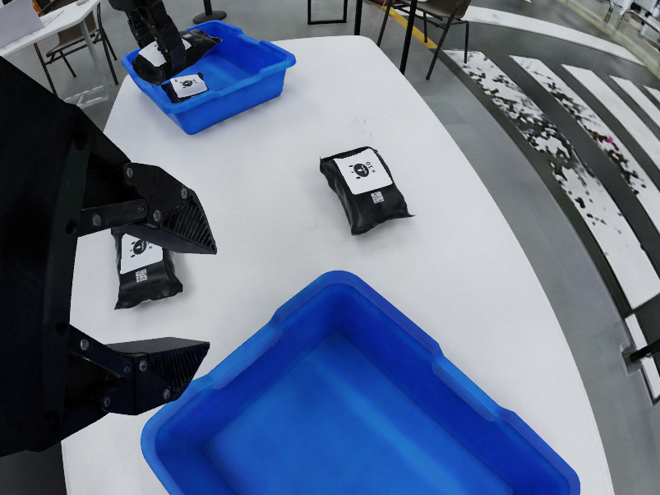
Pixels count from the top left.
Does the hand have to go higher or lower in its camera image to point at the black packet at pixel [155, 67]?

For the fingers to point right at the black packet at pixel [155, 67], the wrist-cam view says move up.

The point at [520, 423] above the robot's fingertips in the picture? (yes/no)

No.

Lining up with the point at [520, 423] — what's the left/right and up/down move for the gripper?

The sideways and vertical offset from the gripper's axis to the point at [520, 423] is 229 mm right and 105 mm down.

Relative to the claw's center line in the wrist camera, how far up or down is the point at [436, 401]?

In the wrist camera image, the vertical offset of the point at [436, 401] from the gripper's pointing line is 93 mm down.

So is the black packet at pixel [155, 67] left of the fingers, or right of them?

Relative to the end effector, the black packet at pixel [155, 67] falls on the left.

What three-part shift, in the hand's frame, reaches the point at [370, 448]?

In gripper coordinates, the offset from the fingertips to the point at [370, 448] is 104 mm right, 139 mm down and 139 mm forward.

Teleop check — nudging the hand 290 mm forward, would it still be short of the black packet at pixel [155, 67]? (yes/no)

No.

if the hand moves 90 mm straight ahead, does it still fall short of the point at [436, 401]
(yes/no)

Yes.

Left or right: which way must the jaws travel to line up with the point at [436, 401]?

For alignment with the point at [436, 401], the direction of travel is right.

